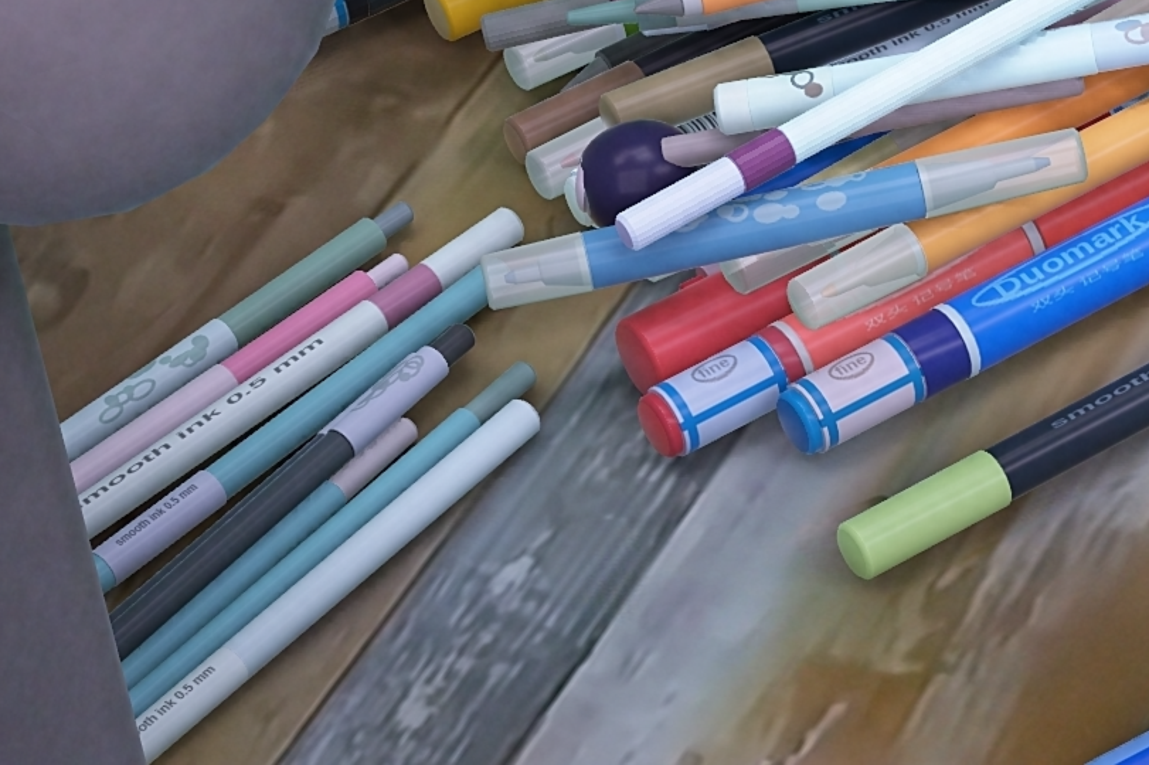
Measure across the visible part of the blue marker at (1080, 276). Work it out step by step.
Real span ~ 1.6 cm
Opposite edges: (1062, 241), (1098, 310)
Span in pixels = sqrt((1098 - 1062)**2 + (310 - 241)**2) = 78 px
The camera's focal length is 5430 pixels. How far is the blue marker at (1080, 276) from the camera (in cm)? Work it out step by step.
Depth = focal length * real span / span in pixels = 5430 * 1.6 / 78 = 111.4 cm
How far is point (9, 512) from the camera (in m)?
0.82
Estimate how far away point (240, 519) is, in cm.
111.7
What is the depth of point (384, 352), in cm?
115.9
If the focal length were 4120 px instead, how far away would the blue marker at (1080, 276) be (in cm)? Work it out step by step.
Depth = focal length * real span / span in pixels = 4120 * 1.6 / 78 = 84.5 cm
